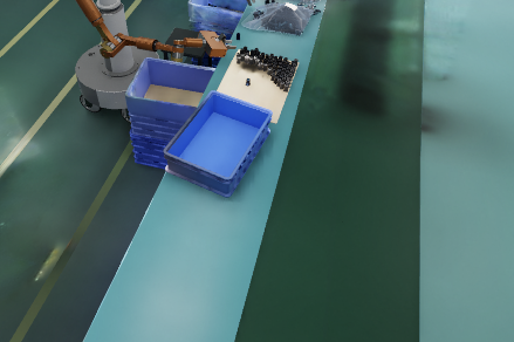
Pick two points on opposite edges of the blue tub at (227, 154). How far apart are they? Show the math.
True size ~ 30.5 cm
Opposite edges: (186, 121), (252, 161)
Apparent size = sqrt((252 - 186)**2 + (161 - 121)**2) = 77 px
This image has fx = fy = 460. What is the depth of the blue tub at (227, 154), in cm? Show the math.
Depth = focal length * true size / apparent size = 460 * 30.5 / 77 = 182.2 cm
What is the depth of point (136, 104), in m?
2.445
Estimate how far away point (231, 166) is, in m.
1.795
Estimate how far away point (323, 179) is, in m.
1.772
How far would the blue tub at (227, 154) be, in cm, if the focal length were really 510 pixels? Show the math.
Depth = focal length * true size / apparent size = 510 * 30.5 / 77 = 202.0 cm
